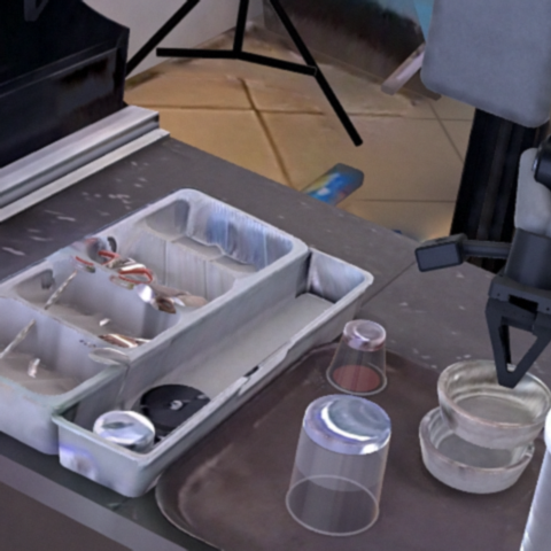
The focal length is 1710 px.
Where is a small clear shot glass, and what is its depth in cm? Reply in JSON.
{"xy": [352, 356], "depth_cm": 160.0}
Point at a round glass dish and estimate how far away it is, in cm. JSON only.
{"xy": [493, 425], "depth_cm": 146.2}
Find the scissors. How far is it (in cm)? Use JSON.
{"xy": [139, 270], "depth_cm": 165.5}
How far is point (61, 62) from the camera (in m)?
1.887
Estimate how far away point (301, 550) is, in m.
1.407
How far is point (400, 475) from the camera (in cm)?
151.7
